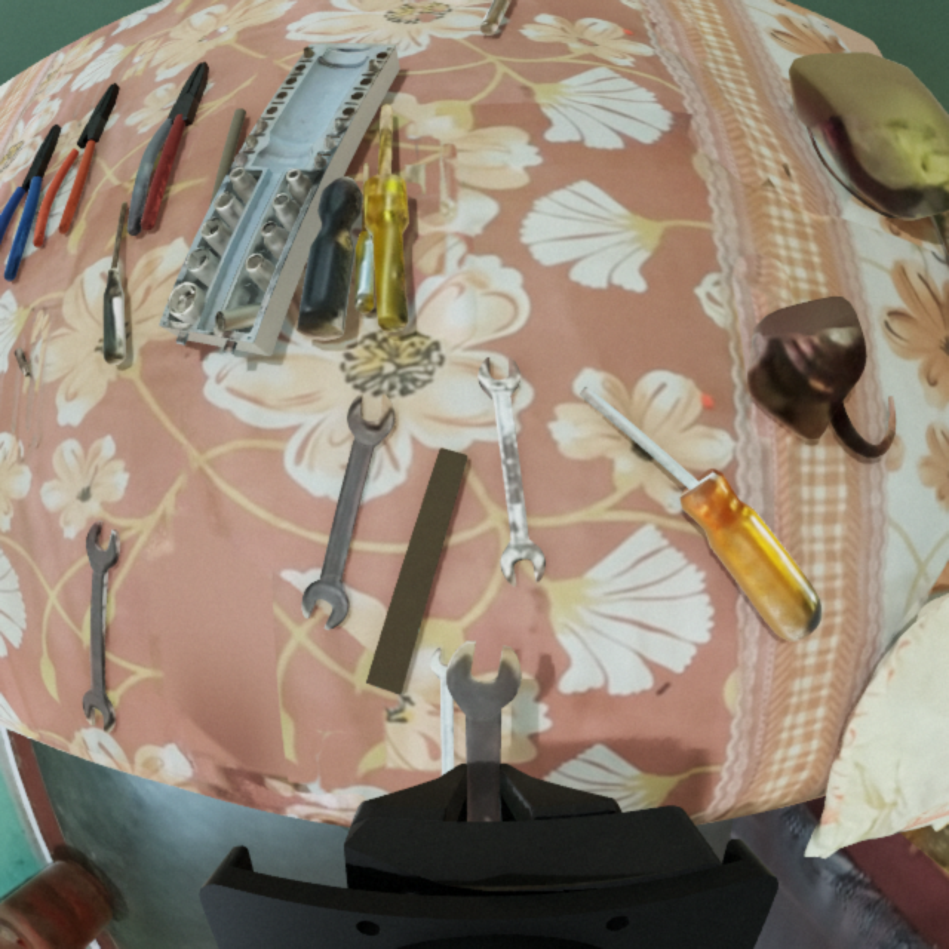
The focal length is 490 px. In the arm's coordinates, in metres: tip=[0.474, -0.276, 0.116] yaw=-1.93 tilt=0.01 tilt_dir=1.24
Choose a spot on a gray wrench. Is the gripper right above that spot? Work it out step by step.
Gray wrench: pixel (101, 700)
Going straight down, the gripper lands at: (482, 720)
Error right in the picture ≈ -0.216 m
Error up in the picture ≈ -0.016 m (measured parallel to the ground, though from here the point appears above the landing spot)
Picture right, in the arm's axes = (cos(yaw), sin(yaw)) = (cos(-1.93), sin(-1.93)) = (-0.352, -0.936)
Picture up, in the arm's axes = (-sin(yaw), cos(yaw)) = (0.936, -0.352)
Move = error right × picture right + error up × picture up = -0.216 × (-0.352, -0.936) + (-0.016) × (0.936, -0.352) = (0.061, 0.208) m
Goal = tip + move = (0.474, -0.276) + (0.061, 0.208) = (0.535, -0.068) m
Length of the move = √(0.061² + 0.208²) = 0.217 m
Lined up (within 0.02 m)? 0.217 ≥ 0.02, so no
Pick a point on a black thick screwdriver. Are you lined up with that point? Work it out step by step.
Black thick screwdriver: pixel (335, 273)
Going straight down, the gripper lands at: (482, 720)
Error right in the picture ≈ -0.066 m
Error up in the picture ≈ 0.202 m
Picture right, in the arm's axes = (cos(yaw), sin(yaw)) = (cos(-1.93), sin(-1.93)) = (-0.352, -0.936)
Picture up, in the arm's axes = (-sin(yaw), cos(yaw)) = (0.936, -0.352)
Move = error right × picture right + error up × picture up = -0.066 × (-0.352, -0.936) + 0.202 × (0.936, -0.352) = (0.212, -0.009) m
Goal = tip + move = (0.474, -0.276) + (0.212, -0.009) = (0.686, -0.285) m
Length of the move = √(0.212² + (-0.009)²) = 0.212 m
Lined up (within 0.02 m)? 0.212 ≥ 0.02, so no
